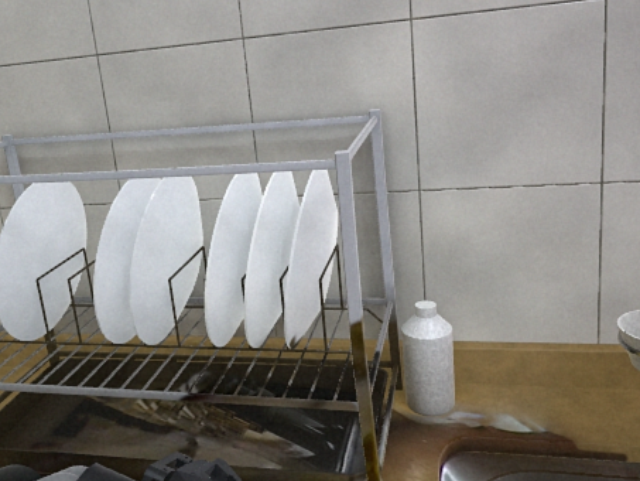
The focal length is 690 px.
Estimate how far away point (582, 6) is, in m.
0.73
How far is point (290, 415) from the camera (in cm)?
83.5
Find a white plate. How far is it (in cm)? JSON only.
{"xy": [305, 252], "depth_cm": 64.8}
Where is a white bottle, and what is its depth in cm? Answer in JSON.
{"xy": [431, 360], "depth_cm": 78.4}
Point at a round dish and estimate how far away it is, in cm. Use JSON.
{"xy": [635, 328], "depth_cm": 61.1}
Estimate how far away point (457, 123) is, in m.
0.80
